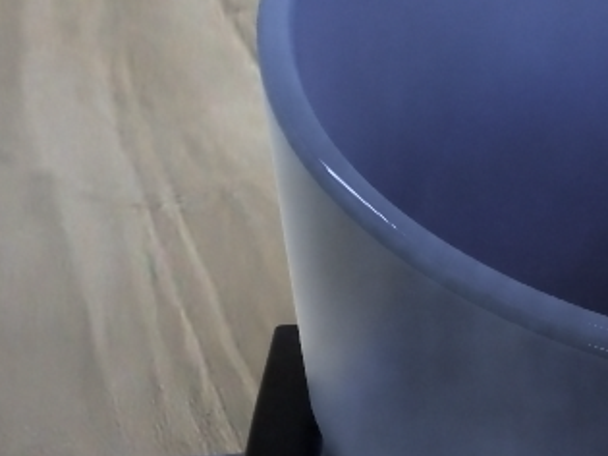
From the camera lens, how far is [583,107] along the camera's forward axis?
164 mm

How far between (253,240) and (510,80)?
0.156 metres

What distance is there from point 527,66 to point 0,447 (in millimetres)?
170

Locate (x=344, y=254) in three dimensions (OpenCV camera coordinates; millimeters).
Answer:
(3, 2, 100)

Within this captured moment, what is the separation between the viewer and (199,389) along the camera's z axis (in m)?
0.293

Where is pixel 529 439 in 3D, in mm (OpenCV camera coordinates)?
(16, 15, 96)

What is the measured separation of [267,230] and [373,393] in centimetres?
20.2

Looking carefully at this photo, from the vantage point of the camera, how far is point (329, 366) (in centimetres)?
11.6

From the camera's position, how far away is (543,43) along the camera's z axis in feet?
0.515

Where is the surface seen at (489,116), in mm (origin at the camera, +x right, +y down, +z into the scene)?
(22, -13, 160)

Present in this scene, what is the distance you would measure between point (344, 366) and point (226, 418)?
0.182 meters

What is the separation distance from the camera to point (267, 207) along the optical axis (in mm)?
312

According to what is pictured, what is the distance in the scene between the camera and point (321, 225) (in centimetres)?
10.2

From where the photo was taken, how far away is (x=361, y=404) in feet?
0.368

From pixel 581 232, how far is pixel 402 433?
0.076m

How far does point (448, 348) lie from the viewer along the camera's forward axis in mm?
95

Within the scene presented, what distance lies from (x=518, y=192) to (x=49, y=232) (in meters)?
0.164

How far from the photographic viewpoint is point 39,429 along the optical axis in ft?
0.953
